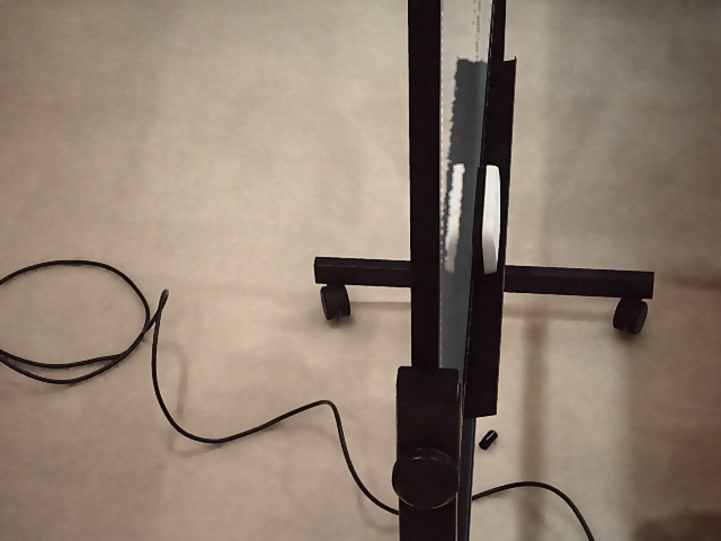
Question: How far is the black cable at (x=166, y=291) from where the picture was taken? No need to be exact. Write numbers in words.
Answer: two hundred seventy centimetres

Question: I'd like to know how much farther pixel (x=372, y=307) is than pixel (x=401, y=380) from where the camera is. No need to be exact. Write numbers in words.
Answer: one hundred sixty-nine centimetres

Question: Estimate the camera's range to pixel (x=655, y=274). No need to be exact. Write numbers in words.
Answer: two hundred ninety-two centimetres

